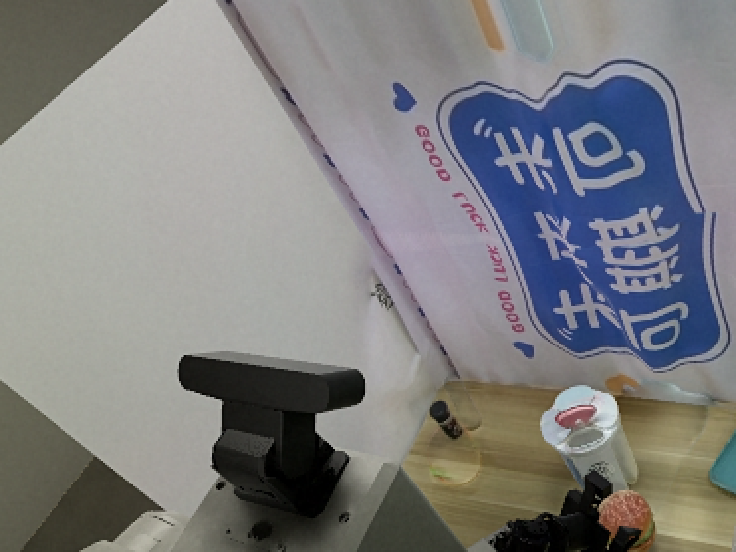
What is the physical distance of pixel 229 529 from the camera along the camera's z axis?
698 mm

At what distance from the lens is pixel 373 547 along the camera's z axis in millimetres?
652

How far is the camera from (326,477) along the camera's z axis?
68.2 centimetres

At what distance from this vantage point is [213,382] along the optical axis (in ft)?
2.270
